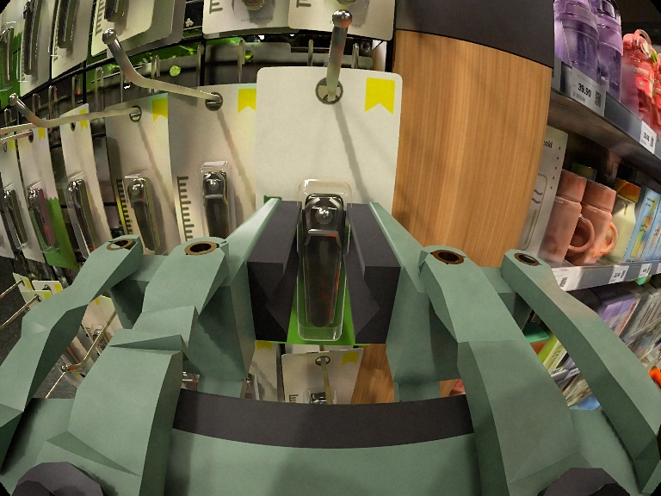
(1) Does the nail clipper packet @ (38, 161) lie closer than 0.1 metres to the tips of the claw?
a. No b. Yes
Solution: a
